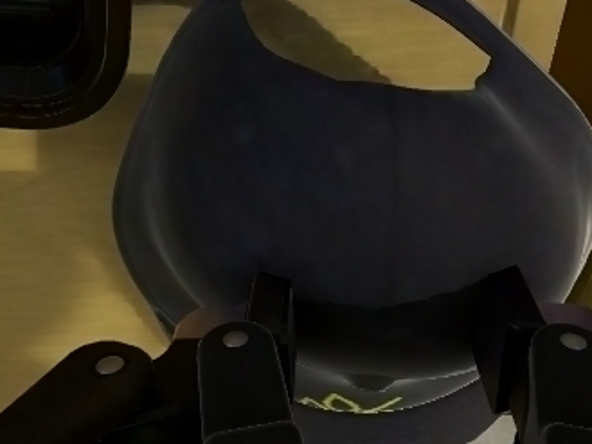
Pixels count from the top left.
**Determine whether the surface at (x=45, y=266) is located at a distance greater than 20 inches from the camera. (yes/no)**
No.

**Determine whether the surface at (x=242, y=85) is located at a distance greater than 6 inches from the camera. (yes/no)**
No.

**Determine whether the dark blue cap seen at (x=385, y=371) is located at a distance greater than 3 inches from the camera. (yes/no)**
Yes.

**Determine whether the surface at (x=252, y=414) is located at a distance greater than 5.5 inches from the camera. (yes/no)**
No.

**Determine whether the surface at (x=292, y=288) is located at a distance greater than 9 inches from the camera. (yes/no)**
No.

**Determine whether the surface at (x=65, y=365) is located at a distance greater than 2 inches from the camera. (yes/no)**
Yes.

